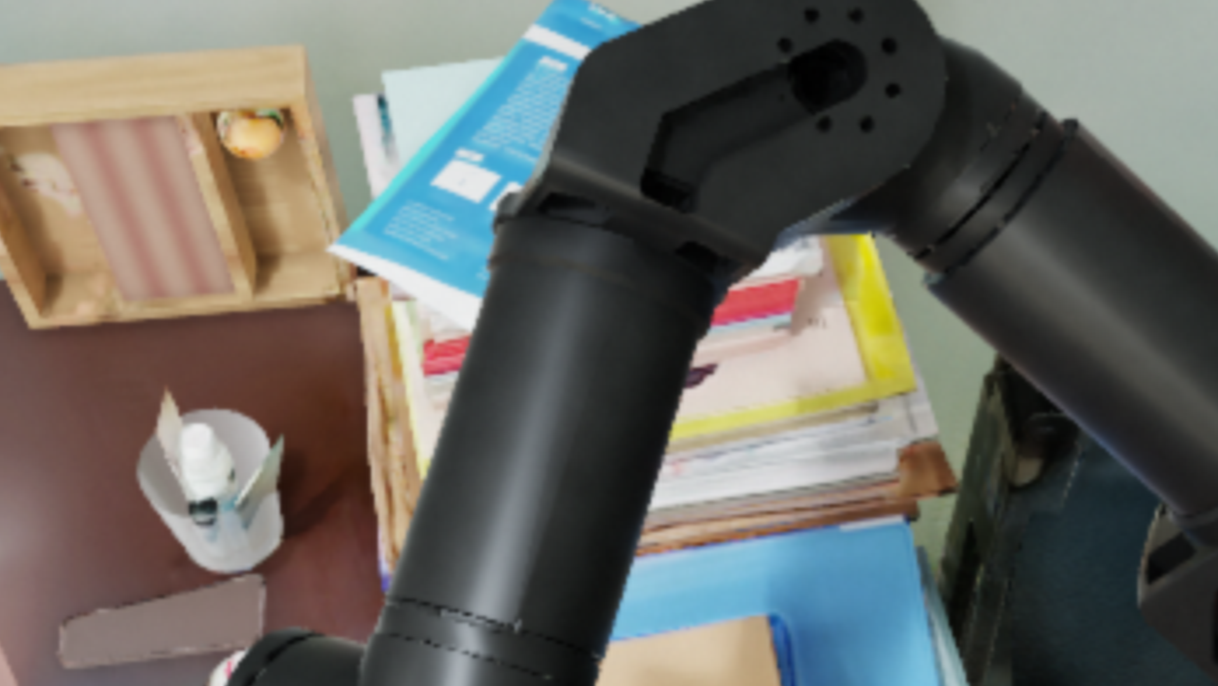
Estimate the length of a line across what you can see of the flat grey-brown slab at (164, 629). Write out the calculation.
True size ≈ 11.8 cm
Opposite edges: (59, 653), (262, 608)
Size in pixels = √((262 − 59)² + (653 − 608)²) = 208 px
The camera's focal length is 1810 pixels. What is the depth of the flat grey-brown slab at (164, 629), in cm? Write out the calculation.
Distance from the camera = focal length × true size ÷ size in pixels = 1810 × 11.8 ÷ 208 = 102.7 cm
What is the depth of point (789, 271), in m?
0.997
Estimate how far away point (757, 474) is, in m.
1.118
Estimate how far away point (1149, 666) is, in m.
1.707
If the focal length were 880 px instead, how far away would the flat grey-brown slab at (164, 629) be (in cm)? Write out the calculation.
Distance from the camera = focal length × true size ÷ size in pixels = 880 × 11.8 ÷ 208 = 49.9 cm
